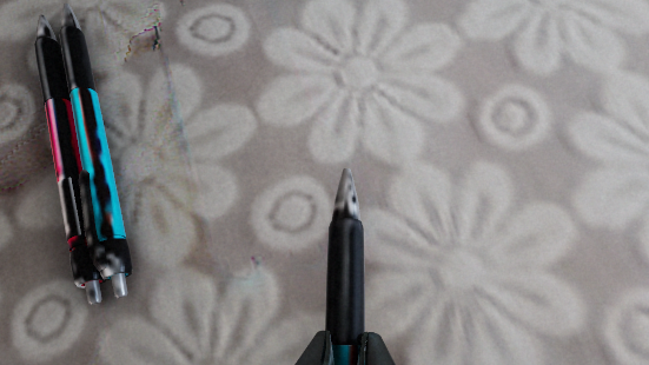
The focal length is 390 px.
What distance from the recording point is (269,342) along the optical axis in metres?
0.140

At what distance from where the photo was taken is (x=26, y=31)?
0.650 feet

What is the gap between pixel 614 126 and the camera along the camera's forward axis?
0.162 m

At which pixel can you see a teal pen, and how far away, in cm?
(94, 192), 15.5 cm

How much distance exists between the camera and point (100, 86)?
0.185 metres

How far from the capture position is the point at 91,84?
0.177 metres

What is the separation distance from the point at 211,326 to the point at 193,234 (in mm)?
37

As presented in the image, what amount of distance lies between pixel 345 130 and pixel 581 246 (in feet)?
0.345

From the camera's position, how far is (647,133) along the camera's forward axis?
0.526 feet

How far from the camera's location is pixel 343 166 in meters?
0.164

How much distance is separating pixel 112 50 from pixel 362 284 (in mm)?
168

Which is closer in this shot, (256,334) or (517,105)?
(256,334)

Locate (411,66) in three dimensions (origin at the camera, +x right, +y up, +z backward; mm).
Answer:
(40, 51, -179)

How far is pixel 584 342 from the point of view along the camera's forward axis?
0.437ft

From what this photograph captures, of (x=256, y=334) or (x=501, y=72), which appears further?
(x=501, y=72)

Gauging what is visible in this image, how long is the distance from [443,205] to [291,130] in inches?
2.82

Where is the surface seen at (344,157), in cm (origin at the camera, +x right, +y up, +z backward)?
(0.9, 1.0, -16.5)
